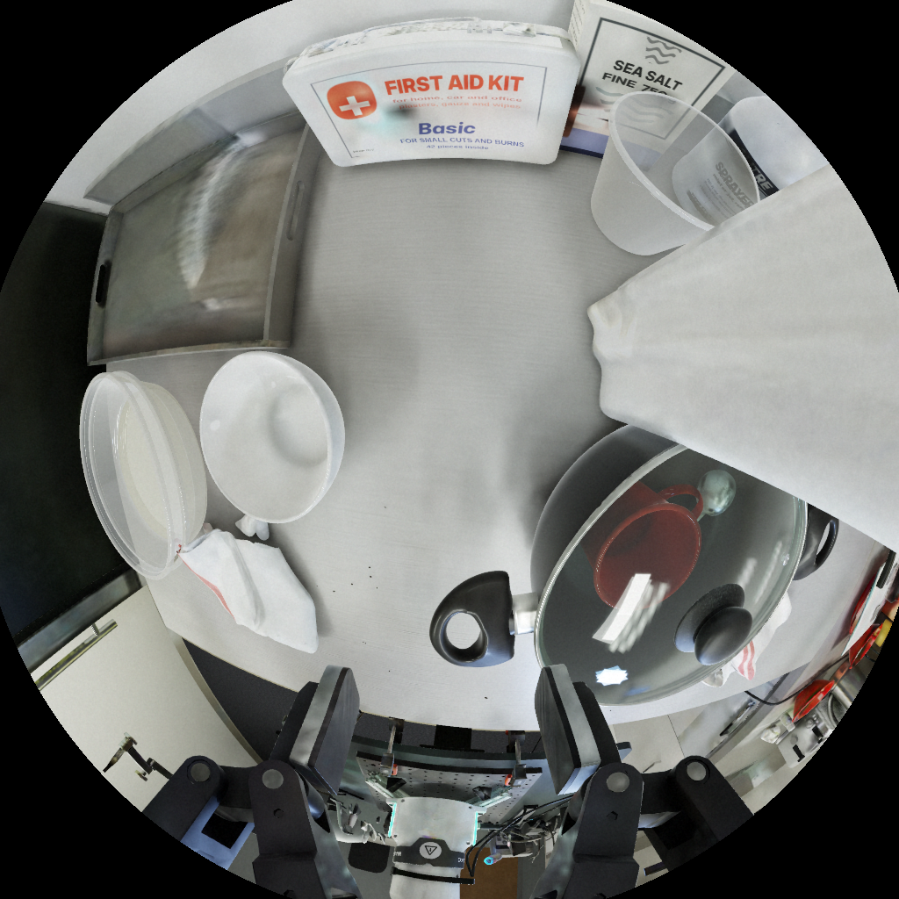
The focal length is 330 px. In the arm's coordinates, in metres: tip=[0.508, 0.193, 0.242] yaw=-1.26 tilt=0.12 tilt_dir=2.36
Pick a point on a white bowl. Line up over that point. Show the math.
White bowl: at (269, 426)
Where the gripper would land: (472, 480)
Gap right in the picture ≈ -0.190 m
Gap up in the picture ≈ 0.049 m
Picture right, in the arm's axes = (cos(yaw), sin(yaw)) = (cos(-1.26), sin(-1.26)) = (0.306, -0.952)
Picture up, in the arm's axes = (-sin(yaw), cos(yaw)) = (0.952, 0.306)
Move = gap right × picture right + gap up × picture up = -0.190 × (0.306, -0.952) + 0.049 × (0.952, 0.306) = (-0.011, 0.196) m
Goal = tip + move = (0.508, 0.193) + (-0.011, 0.196) = (0.497, 0.389) m
Length of the move = √((-0.011)² + 0.196²) = 0.196 m
Lined up already (within 0.02 m)? 0.196 ≥ 0.02, so no
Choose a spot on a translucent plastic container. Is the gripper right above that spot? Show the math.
Translucent plastic container: at (656, 140)
Where the gripper would land: (472, 480)
Gap right in the picture ≈ 0.150 m
Gap up in the picture ≈ 0.295 m
Picture right, in the arm's axes = (cos(yaw), sin(yaw)) = (cos(-1.26), sin(-1.26)) = (0.306, -0.952)
Picture up, in the arm's axes = (-sin(yaw), cos(yaw)) = (0.952, 0.306)
Move = gap right × picture right + gap up × picture up = 0.150 × (0.306, -0.952) + 0.295 × (0.952, 0.306) = (0.327, -0.053) m
Goal = tip + move = (0.508, 0.193) + (0.327, -0.053) = (0.835, 0.140) m
Length of the move = √(0.327² + (-0.053)²) = 0.331 m
Lined up (within 0.02 m)? 0.331 ≥ 0.02, so no
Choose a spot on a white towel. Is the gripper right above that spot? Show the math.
White towel: at (248, 576)
Where the gripper would land: (472, 480)
Gap right in the picture ≈ -0.256 m
Gap up in the picture ≈ -0.128 m
Picture right, in the arm's axes = (cos(yaw), sin(yaw)) = (cos(-1.26), sin(-1.26)) = (0.306, -0.952)
Picture up, in the arm's axes = (-sin(yaw), cos(yaw)) = (0.952, 0.306)
Move = gap right × picture right + gap up × picture up = -0.256 × (0.306, -0.952) + (-0.128) × (0.952, 0.306) = (-0.200, 0.205) m
Goal = tip + move = (0.508, 0.193) + (-0.200, 0.205) = (0.308, 0.398) m
Length of the move = √((-0.200)² + 0.205²) = 0.286 m
Lined up (within 0.02 m)? 0.286 ≥ 0.02, so no
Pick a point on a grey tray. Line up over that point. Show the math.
Grey tray: at (200, 279)
Where the gripper would land: (472, 480)
Gap right in the picture ≈ -0.296 m
Gap up in the picture ≈ 0.216 m
Picture right, in the arm's axes = (cos(yaw), sin(yaw)) = (cos(-1.26), sin(-1.26)) = (0.306, -0.952)
Picture up, in the arm's axes = (-sin(yaw), cos(yaw)) = (0.952, 0.306)
Move = gap right × picture right + gap up × picture up = -0.296 × (0.306, -0.952) + 0.216 × (0.952, 0.306) = (0.115, 0.348) m
Goal = tip + move = (0.508, 0.193) + (0.115, 0.348) = (0.623, 0.541) m
Length of the move = √(0.115² + 0.348²) = 0.367 m
Lined up already (within 0.02 m)? 0.367 ≥ 0.02, so no
